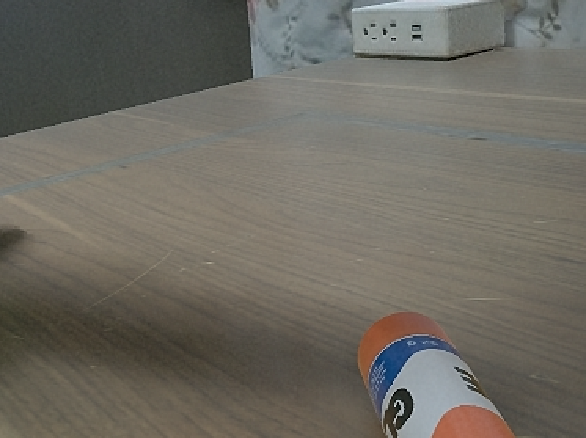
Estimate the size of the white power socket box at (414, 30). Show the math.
Actual size ≈ 15.1 cm
Opposite edges: (352, 33), (504, 27)
Apparent size = √((504 − 352)² + (33 − 27)²) = 152 px
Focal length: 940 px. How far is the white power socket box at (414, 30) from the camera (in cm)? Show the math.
Depth = focal length × actual size ÷ apparent size = 940 × 15.1 ÷ 152 = 93.4 cm
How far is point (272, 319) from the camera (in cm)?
34.7
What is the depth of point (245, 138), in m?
0.664
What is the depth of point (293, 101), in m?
0.780
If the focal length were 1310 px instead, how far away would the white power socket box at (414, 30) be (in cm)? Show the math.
Depth = focal length × actual size ÷ apparent size = 1310 × 15.1 ÷ 152 = 130.1 cm
